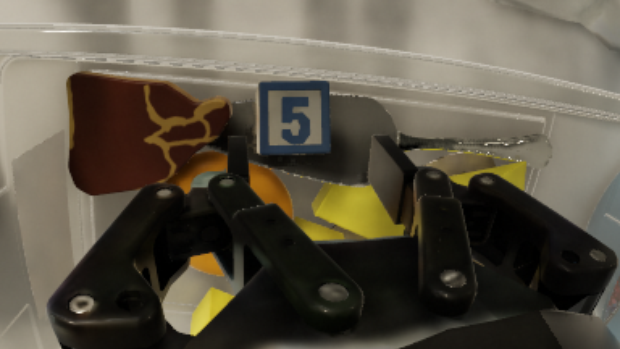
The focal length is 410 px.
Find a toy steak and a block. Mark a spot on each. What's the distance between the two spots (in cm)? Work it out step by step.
Toy steak: at (141, 133), depth ≈ 18.6 cm
Block: at (294, 121), depth ≈ 16.8 cm
Difference in the image plane ≈ 6.9 cm
Depth difference = 18.6 - 16.8 = 1.8 cm
Total distance = sqrt(difference in the image plane^2 + depth difference^2) = sqrt(6.9^2 + 1.8^2) = 7.1 cm
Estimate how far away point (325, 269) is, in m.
0.078
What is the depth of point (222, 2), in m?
0.191
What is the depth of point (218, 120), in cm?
18.2
